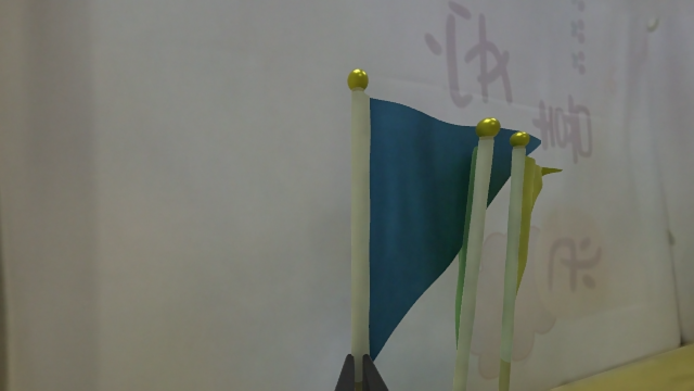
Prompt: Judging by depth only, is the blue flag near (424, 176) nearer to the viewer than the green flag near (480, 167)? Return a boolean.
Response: False

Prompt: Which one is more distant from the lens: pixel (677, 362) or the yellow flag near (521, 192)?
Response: Pixel (677, 362) sits farther back.

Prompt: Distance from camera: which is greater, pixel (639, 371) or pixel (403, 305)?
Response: Pixel (639, 371) lies farther out.

